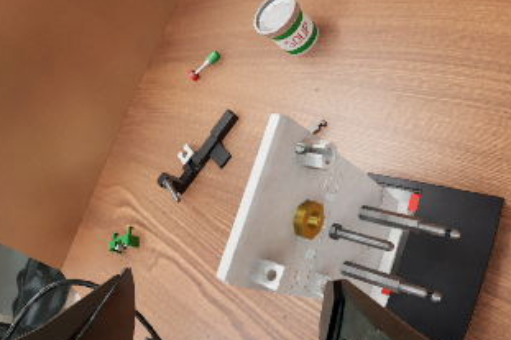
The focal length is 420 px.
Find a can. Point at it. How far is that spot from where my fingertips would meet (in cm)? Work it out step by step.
Where the fingertips would meet: at (231, 299), depth ≈ 9.8 cm
Can: at (301, 32), depth ≈ 56.7 cm
Ahead = object depth − fingertip depth = 56.7 − 9.8 = 46.9 cm
Right of the fingertips ≈ 10.8 cm
Down from the fingertips ≈ -23.9 cm
Straight-line distance = √(ahead² + right² + down²) = √(46.9² + 10.8² + (-23.9)²) = 53.7 cm
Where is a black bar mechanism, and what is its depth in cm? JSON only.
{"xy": [204, 153], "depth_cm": 66.2}
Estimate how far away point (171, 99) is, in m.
0.801
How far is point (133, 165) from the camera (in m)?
0.820
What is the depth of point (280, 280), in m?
0.255
